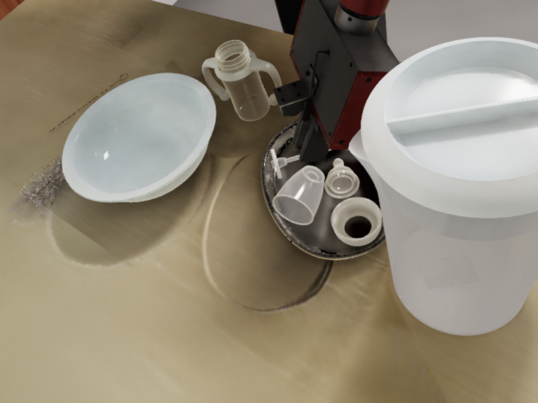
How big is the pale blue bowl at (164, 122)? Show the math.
Physical size ~ 20.1 cm
Opposite edges: (65, 178), (214, 103)
Apparent size = sqrt((214 - 65)**2 + (178 - 103)**2) = 167 px
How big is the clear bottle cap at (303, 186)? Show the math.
Physical size ~ 6.6 cm
Opposite edges: (287, 220), (314, 166)
Apparent size = sqrt((314 - 287)**2 + (220 - 166)**2) = 60 px
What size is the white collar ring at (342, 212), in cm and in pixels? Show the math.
Physical size ~ 5.0 cm
Opposite edges: (331, 221), (381, 221)
Apparent size = 381 - 331 = 50 px
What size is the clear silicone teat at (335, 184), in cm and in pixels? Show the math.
Physical size ~ 3.6 cm
Opposite edges: (327, 193), (351, 169)
Apparent size = sqrt((351 - 327)**2 + (193 - 169)**2) = 34 px
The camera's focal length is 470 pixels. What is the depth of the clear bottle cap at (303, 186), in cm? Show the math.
Distance = focal length * physical size / apparent size = 470 * 6.6 / 60 = 51.7 cm
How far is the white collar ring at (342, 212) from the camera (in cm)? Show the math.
Distance = focal length * physical size / apparent size = 470 * 5.0 / 50 = 47.0 cm
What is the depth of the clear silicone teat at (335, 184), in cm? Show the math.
Distance = focal length * physical size / apparent size = 470 * 3.6 / 34 = 49.8 cm
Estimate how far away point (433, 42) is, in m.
1.67
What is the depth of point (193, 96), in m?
0.61
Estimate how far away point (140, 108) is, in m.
0.65
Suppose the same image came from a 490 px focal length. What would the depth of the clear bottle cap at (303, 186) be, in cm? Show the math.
Distance = focal length * physical size / apparent size = 490 * 6.6 / 60 = 53.9 cm
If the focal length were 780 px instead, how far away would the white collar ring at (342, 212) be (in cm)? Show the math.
Distance = focal length * physical size / apparent size = 780 * 5.0 / 50 = 78.0 cm
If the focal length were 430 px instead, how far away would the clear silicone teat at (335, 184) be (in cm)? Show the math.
Distance = focal length * physical size / apparent size = 430 * 3.6 / 34 = 45.5 cm
